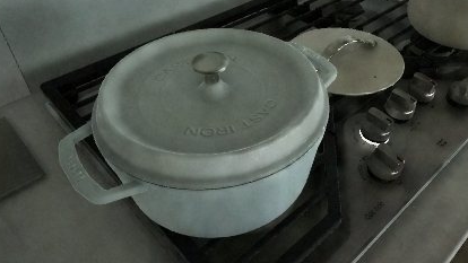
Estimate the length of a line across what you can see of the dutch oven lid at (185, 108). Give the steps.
Real size ≈ 22.4 cm
Opposite edges: (92, 108), (328, 108)
Size in the image = 328 − 92 = 236 px
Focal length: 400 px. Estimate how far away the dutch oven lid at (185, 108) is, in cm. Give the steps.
Depth = focal length × real size / size in the image = 400 × 22.4 / 236 = 38.0 cm
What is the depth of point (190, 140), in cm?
36.0
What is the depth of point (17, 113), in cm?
63.5
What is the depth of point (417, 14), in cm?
71.3
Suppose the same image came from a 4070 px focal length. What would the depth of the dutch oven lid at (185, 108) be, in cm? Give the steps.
Depth = focal length × real size / size in the image = 4070 × 22.4 / 236 = 386.3 cm
